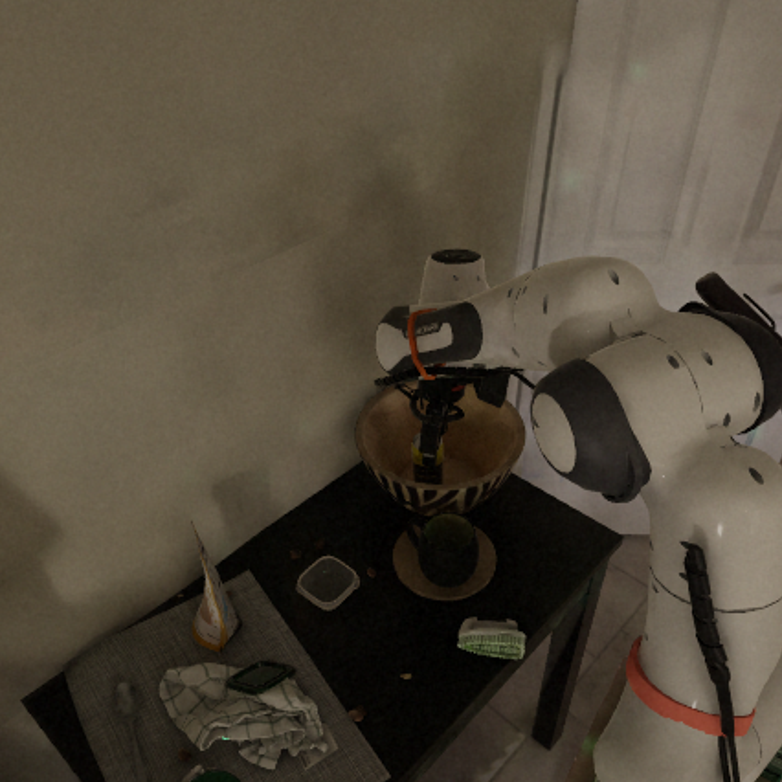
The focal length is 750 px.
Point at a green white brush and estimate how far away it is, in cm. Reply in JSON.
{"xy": [489, 632], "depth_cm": 117.8}
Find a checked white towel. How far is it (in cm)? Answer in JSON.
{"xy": [281, 724], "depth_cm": 105.6}
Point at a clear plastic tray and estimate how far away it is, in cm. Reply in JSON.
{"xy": [323, 579], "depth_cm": 130.7}
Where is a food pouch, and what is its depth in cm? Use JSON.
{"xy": [217, 608], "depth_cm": 111.3}
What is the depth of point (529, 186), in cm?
153.5
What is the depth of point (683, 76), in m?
1.457
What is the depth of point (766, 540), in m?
0.554
